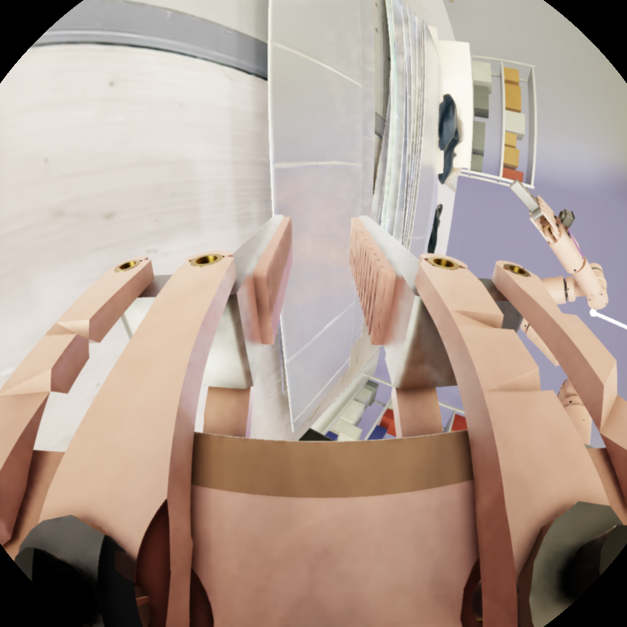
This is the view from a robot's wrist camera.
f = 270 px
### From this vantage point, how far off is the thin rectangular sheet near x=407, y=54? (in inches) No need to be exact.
about 7in

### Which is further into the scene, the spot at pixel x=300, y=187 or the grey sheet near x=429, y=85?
the grey sheet near x=429, y=85

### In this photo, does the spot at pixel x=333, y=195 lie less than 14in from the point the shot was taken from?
yes

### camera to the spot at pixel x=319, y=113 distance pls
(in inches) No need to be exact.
about 5in

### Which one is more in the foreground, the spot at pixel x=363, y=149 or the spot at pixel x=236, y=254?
the spot at pixel x=236, y=254

